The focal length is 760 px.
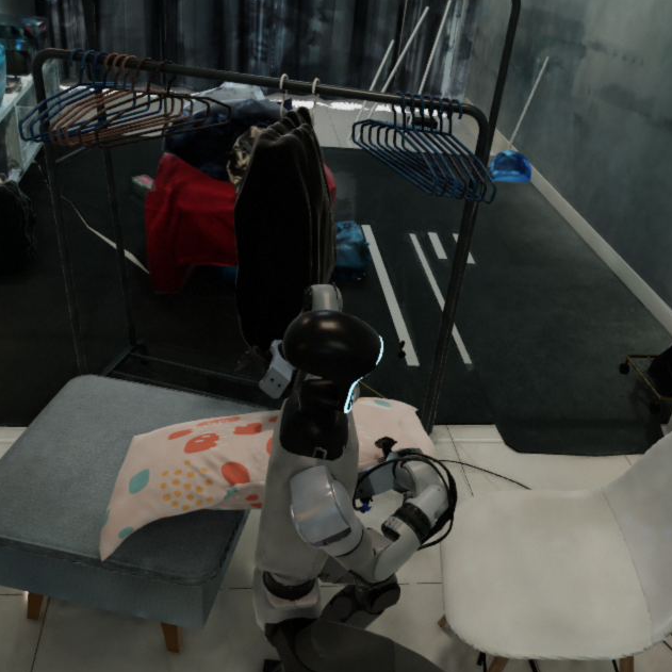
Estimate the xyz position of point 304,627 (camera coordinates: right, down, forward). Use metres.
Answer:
(-0.057, 0.518, 1.345)

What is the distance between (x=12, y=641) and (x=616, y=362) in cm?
241.7

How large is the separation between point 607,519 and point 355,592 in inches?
23.07

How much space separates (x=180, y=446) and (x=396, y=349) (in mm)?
1607

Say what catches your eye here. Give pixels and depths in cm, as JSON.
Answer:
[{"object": "clothes rack", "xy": [117, 230], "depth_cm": 236.4}, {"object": "black garment", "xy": [288, 207], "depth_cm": 172.2}, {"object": "pink pillow", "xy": [198, 475], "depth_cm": 148.0}]

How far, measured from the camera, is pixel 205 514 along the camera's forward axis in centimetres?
168.0

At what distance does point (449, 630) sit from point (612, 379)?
146.4 centimetres

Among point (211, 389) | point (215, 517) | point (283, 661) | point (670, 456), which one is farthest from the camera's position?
point (211, 389)

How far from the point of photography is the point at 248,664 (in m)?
1.807

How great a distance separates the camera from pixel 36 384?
2.626 meters

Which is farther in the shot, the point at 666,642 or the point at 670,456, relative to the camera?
the point at 666,642

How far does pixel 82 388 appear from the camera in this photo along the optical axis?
2026 millimetres

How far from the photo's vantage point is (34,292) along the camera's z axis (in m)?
3.153

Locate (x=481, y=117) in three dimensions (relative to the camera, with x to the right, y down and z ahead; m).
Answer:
(0.330, -0.494, 1.717)

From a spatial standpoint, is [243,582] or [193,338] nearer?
[243,582]

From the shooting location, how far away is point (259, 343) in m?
1.901

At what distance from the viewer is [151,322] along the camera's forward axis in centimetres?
304.5

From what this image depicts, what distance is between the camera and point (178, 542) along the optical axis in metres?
1.606
